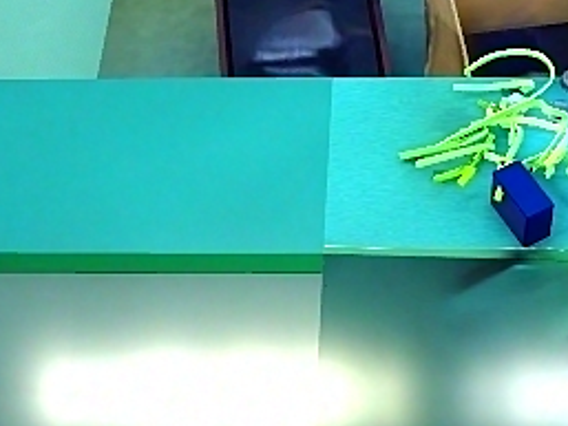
1. Depth of the dark blue box seen at (529, 226) from the viewer, in cm? No need to be exact. Reply in plain English.
Estimated at 245 cm.
2. How far is pixel (332, 109) away from the dark blue box seen at (529, 226), in cm? No need to be exact. Reply in plain English.
Estimated: 52 cm.
3. For the log: distance between pixel (226, 5) and pixel (264, 318), in cm? No need to be exact. Reply in plain English.
roughly 127 cm
4. How far away from the viewer does pixel (509, 365) sit, in cm? No need to be exact. Reply in plain English.
239 cm.
5. By what amount is pixel (226, 5) deeper than pixel (323, 334), in cm? No need to be exact. Reply in plain English.
Roughly 105 cm farther from the camera.
6. What is the depth value of pixel (332, 109), in cm? No need to be exact. Reply in plain English.
Somewhere near 274 cm.
7. the depth at pixel (345, 155), in cm? No need to be exact. Reply in plain English.
Depth: 267 cm.
8. Depth to pixel (5, 336), please. [cm] No need to be exact. Reply in plain English.
252 cm, roughly.
